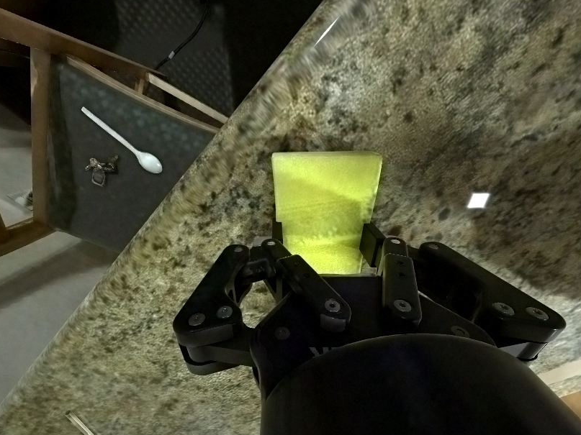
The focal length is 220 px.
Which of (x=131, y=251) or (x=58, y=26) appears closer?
(x=131, y=251)

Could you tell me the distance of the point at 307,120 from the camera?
15.7 centimetres

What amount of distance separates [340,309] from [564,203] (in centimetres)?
24.4

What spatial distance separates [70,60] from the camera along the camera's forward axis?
17.06 inches

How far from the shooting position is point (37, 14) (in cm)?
82.3

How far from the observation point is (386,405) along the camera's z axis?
0.112 ft

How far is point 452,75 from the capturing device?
0.15m

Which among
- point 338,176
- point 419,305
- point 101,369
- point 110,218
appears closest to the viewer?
point 419,305

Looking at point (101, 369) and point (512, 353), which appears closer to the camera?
point (512, 353)

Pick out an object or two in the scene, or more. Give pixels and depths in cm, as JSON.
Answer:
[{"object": "white plastic spoon", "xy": [152, 163], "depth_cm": 45.6}, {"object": "wooden chair", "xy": [54, 107], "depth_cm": 43.1}]

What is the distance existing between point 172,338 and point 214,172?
0.670 ft

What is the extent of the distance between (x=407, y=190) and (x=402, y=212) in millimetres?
19

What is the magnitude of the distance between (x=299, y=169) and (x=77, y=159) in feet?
1.85

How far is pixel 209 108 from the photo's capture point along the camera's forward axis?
2.577ft

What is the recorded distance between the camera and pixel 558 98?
0.16 m

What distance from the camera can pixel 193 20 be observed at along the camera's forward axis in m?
0.89

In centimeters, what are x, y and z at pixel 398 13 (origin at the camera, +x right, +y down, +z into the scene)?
(6.0, -11.4, 14.0)

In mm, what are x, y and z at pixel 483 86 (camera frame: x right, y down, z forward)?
(123, -82, 157)
